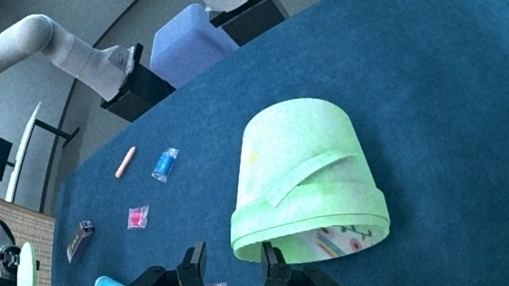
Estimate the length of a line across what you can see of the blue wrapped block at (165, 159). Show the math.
Actual size ≈ 6.7 cm
Endpoints: (158, 179), (171, 148)
Size in the image = √((171 - 158)² + (179 - 148)²) = 34 px
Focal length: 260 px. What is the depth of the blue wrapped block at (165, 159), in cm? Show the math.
Depth = focal length × actual size / size in the image = 260 × 6.7 / 34 = 51.2 cm
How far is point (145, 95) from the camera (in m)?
0.806
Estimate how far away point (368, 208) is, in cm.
15.3
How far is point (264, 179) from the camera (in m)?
0.192
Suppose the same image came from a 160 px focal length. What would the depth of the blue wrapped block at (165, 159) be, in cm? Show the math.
Depth = focal length × actual size / size in the image = 160 × 6.7 / 34 = 31.5 cm
